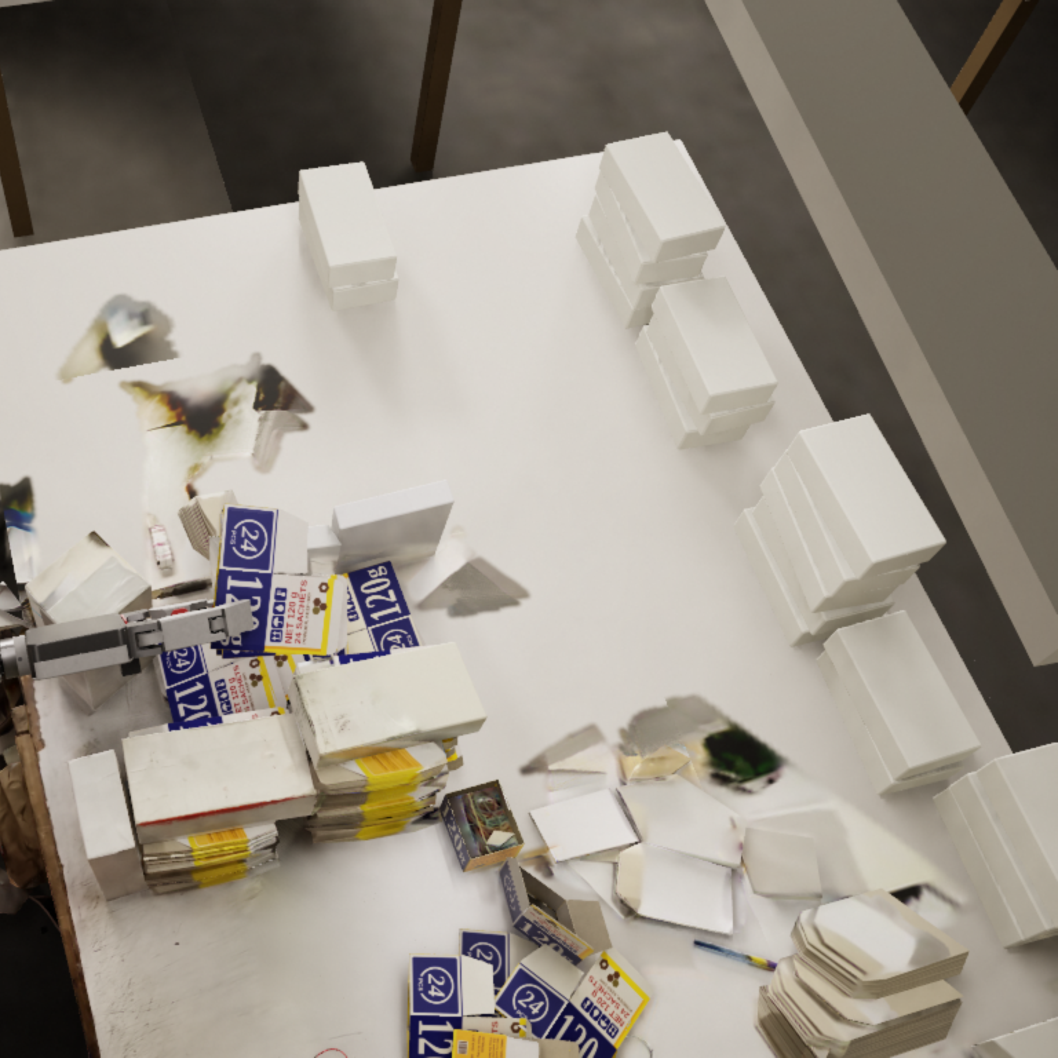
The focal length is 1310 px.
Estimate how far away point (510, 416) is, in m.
2.23
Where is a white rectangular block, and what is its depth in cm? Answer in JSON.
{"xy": [401, 697], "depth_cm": 170.4}
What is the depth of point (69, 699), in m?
1.93
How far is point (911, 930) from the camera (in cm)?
178.1
